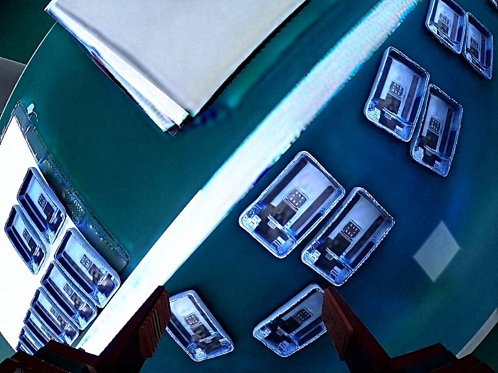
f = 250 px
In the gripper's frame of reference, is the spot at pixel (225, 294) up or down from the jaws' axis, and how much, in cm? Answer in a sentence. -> For the arm to point straight at the spot at pixel (225, 294), its up/down shift in the gripper frame is 7.1 centimeters down.
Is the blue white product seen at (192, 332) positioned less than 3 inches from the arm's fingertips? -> No.
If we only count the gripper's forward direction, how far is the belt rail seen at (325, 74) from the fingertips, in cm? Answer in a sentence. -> To be level with the belt rail seen at (325, 74), the gripper must still advance 12.3 centimeters.
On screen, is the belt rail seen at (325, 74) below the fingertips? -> No.
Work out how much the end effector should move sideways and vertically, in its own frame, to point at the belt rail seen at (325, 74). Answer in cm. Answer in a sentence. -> Aligning the claw with the belt rail seen at (325, 74) in the tool frame takes 8.5 centimeters to the right and 18.2 centimeters up.
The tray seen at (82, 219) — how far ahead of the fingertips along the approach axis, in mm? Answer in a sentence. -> Ignoring sideways offset, the tray seen at (82, 219) is ahead of the fingertips along the gripper's axis by 135 millimeters.
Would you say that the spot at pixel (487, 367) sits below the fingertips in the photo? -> Yes.
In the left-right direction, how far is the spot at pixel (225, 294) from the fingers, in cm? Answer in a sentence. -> The left-right offset of the spot at pixel (225, 294) with respect to the end effector is 2.5 centimeters to the left.
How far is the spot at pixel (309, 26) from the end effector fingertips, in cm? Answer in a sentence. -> Right now, the spot at pixel (309, 26) is 28.5 centimeters from the gripper tips.
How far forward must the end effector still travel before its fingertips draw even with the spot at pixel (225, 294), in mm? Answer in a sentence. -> The axial distance from the jaws to the spot at pixel (225, 294) is 134 millimeters.
